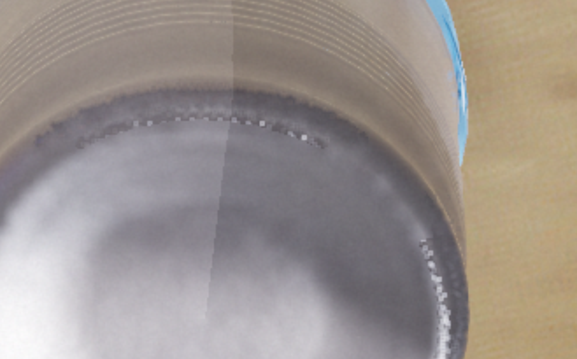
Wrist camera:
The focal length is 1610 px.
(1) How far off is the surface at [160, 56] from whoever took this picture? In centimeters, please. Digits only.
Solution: 14.2
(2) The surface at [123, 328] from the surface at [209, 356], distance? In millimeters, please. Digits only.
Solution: 8
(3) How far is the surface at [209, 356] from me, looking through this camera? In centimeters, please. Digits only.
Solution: 13.9
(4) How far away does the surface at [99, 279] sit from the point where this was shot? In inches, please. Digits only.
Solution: 5.4
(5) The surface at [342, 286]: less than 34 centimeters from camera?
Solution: Yes
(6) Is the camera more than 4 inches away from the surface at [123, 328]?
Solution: Yes
